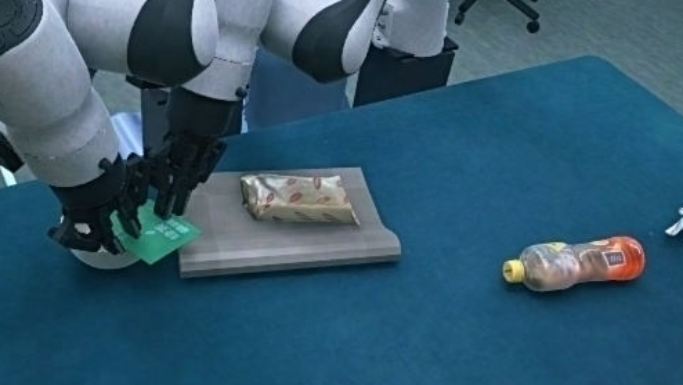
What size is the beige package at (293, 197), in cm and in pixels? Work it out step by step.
Real size ~ 15.6 cm
Opposite edges: (242, 196), (348, 200)
Size in the image = sqrt((348 - 242)**2 + (200 - 196)**2) = 106 px
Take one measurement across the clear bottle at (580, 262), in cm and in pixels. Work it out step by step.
Real size ~ 5.5 cm
Opposite edges: (579, 244), (583, 282)
Size in the image = sqrt((583 - 579)**2 + (282 - 244)**2) = 38 px
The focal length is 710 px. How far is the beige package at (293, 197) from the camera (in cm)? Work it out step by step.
Depth = focal length * real size / size in the image = 710 * 15.6 / 106 = 104.5 cm
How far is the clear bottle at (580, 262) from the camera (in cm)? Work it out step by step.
Depth = focal length * real size / size in the image = 710 * 5.5 / 38 = 102.8 cm
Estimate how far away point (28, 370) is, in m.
0.791
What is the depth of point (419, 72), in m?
1.509
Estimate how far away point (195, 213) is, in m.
1.013
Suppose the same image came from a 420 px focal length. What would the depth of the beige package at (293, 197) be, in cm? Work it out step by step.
Depth = focal length * real size / size in the image = 420 * 15.6 / 106 = 61.8 cm
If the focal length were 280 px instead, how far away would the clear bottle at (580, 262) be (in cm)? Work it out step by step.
Depth = focal length * real size / size in the image = 280 * 5.5 / 38 = 40.5 cm
